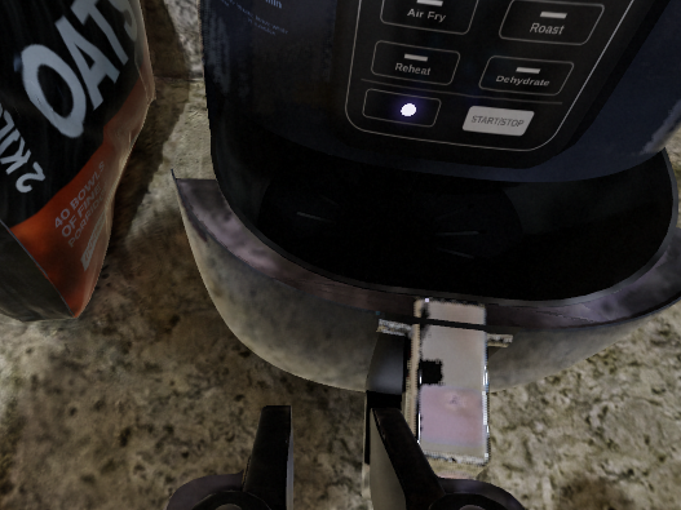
Query: Quick one: is pixel (186, 417) leftward of the tool tip?
Result: Yes
Query: how far should the hand go to the side and up or down to be in front of pixel (75, 191)
Result: 157 millimeters left, 77 millimeters up
Query: What's the horizontal offset of pixel (231, 378) from the tool tip in this view?
Result: 60 millimeters left
Query: Pixel (186, 417): how far in front of the fingers, along the direction the hand points?
Result: About 192 millimeters
